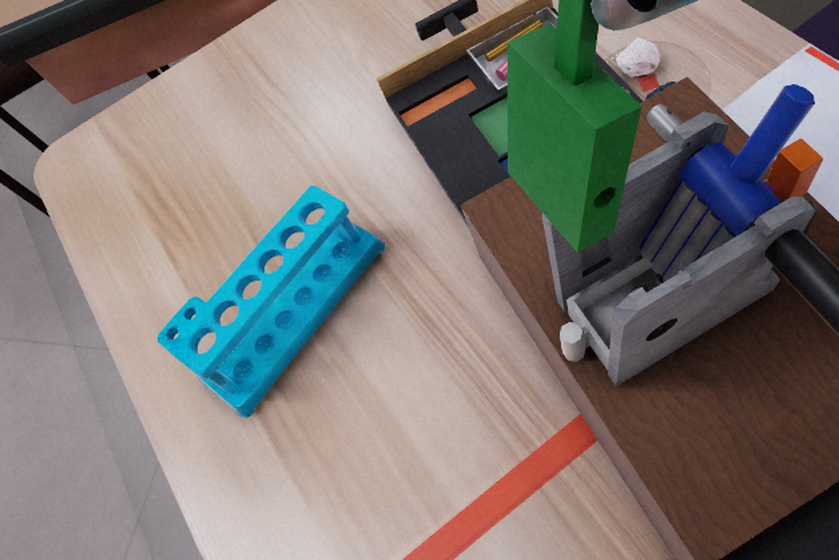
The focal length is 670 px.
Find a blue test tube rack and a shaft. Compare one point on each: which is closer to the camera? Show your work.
Blue test tube rack: pixel (273, 333), depth ≈ 49.5 cm
Shaft: pixel (795, 253), depth ≈ 28.6 cm
Comparison: 28.6 < 49.5
Closer: shaft
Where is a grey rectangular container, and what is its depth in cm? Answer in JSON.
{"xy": [488, 71], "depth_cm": 58.6}
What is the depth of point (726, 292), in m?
0.324
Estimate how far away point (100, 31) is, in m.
0.806
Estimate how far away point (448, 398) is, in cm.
46.3
